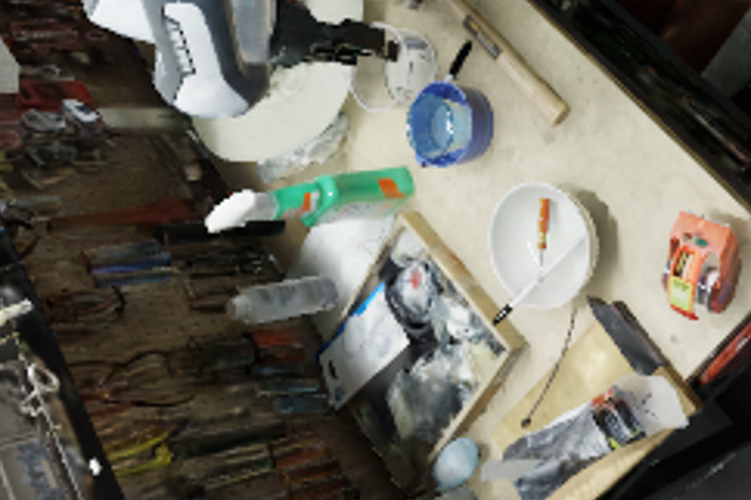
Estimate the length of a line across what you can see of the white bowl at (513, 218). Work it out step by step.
True size ≈ 13.7 cm
Edges: (498, 202), (583, 287)
Size in pixels = √((583 − 498)² + (287 − 202)²) = 120 px
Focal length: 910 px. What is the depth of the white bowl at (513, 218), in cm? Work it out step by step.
Depth = focal length × true size ÷ size in pixels = 910 × 13.7 ÷ 120 = 103.9 cm
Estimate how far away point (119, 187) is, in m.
1.441
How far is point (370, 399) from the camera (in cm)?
130.3
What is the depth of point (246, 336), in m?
1.279
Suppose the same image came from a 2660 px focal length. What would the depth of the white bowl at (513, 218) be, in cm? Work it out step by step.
Depth = focal length × true size ÷ size in pixels = 2660 × 13.7 ÷ 120 = 303.7 cm
